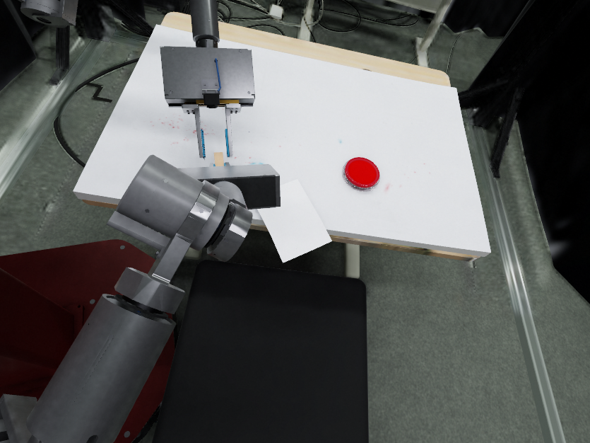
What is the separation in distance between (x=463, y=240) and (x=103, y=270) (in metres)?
0.900

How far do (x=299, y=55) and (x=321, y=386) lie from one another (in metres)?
0.808

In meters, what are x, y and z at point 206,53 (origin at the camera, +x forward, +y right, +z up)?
(0.572, -0.143, 0.275)

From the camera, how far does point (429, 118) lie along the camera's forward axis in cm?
86.0

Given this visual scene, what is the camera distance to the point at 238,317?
0.749 meters

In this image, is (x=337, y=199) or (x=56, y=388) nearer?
(x=56, y=388)

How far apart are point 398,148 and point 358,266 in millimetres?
696

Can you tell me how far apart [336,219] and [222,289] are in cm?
29.4

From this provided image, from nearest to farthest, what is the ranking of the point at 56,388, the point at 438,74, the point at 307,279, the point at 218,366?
the point at 56,388 → the point at 218,366 → the point at 307,279 → the point at 438,74

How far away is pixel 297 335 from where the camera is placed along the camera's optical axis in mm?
747

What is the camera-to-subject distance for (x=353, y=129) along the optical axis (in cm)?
80.5

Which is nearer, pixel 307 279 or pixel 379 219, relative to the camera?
pixel 379 219

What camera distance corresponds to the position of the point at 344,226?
2.227 feet

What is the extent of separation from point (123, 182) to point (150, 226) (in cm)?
42.2

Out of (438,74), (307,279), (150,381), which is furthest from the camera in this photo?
(438,74)

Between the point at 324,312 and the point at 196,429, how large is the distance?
1.050 feet

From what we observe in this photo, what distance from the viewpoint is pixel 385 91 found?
2.904 feet

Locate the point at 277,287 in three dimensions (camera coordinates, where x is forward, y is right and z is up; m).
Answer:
(0.790, -0.037, -0.146)

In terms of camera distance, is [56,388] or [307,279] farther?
[307,279]

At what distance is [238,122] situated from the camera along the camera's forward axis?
763 millimetres

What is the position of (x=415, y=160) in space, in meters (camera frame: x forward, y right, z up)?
(0.786, 0.279, 0.140)

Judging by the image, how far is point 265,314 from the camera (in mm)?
759

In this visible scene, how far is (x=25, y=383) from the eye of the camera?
82.3 centimetres
